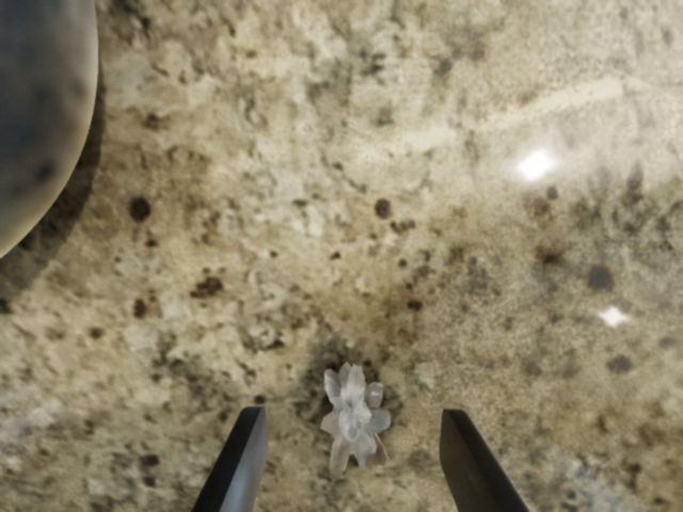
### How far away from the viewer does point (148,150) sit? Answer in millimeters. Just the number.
72

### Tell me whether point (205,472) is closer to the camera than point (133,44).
No.

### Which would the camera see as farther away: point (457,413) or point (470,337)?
point (470,337)

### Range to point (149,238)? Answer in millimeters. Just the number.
77

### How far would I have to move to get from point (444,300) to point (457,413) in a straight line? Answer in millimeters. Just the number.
37

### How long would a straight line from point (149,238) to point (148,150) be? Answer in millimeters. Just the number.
31

